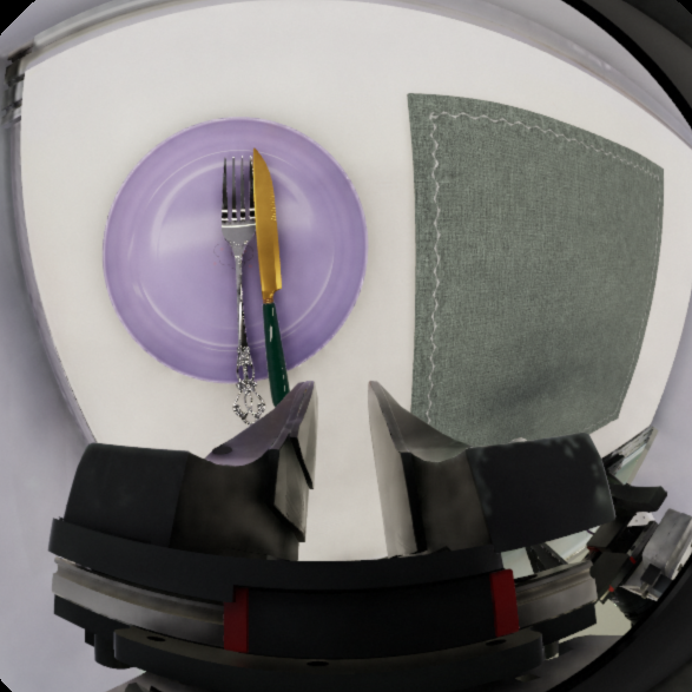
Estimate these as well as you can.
**How far is the surface at (667, 176) from me, looking through this camera?
(1) 68.5 cm (2) 32.2 cm**
2

**i need the depth for the knife located at (267, 204)
(1) 22.0 cm (2) 42.1 cm (3) 153.2 cm (4) 80.3 cm**
1

**As seen in the photo, which lies farther from the camera: the silver fork located at (245, 231) or the grey-green cloth napkin located at (540, 358)?
(1) the silver fork (2) the grey-green cloth napkin**
2

**Less than 40 cm between the lens and the surface at (133, 443)?
(1) No (2) Yes**
2

